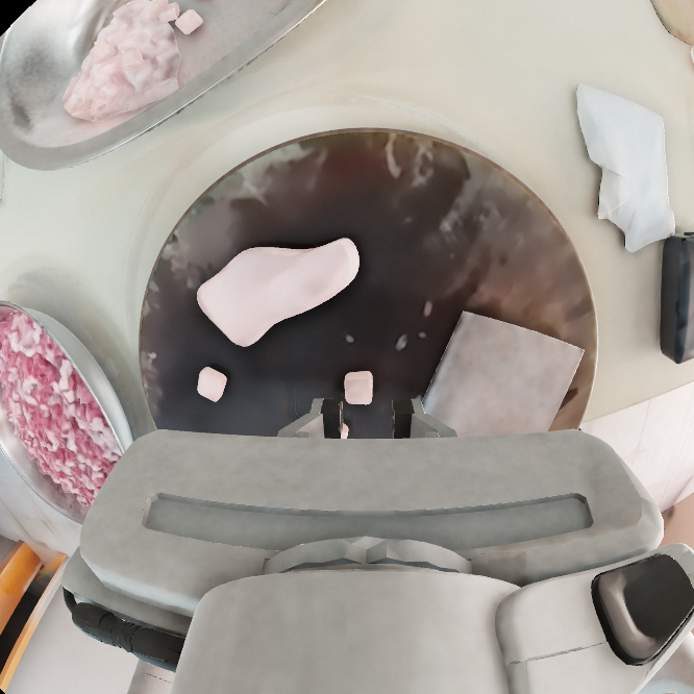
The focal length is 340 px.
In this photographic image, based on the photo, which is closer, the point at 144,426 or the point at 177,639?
the point at 177,639

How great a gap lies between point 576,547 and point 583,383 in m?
0.17

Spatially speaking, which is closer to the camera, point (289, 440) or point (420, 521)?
point (420, 521)

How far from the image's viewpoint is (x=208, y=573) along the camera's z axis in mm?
67

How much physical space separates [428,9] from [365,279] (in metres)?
0.20

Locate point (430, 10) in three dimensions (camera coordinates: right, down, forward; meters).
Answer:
(0.050, -0.226, 0.141)

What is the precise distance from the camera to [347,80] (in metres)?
0.17

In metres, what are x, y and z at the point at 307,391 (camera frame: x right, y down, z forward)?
(-0.023, 0.026, 0.199)

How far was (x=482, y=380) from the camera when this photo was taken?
18.9 cm

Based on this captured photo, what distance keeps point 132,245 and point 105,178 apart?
0.203 feet

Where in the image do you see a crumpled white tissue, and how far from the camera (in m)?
(629, 144), 0.149 m

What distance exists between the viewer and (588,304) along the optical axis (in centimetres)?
17.0

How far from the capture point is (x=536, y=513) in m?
0.08

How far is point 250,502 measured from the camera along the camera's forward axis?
3.64 inches

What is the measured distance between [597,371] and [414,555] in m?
0.25

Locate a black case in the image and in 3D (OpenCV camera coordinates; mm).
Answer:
(692, 311), at (278, -34, 170)

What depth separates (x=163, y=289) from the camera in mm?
180

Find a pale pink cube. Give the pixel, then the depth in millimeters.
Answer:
[358, 387], 184 millimeters

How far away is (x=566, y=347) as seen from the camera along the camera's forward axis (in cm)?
17.8

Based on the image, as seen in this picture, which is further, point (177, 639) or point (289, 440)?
point (289, 440)
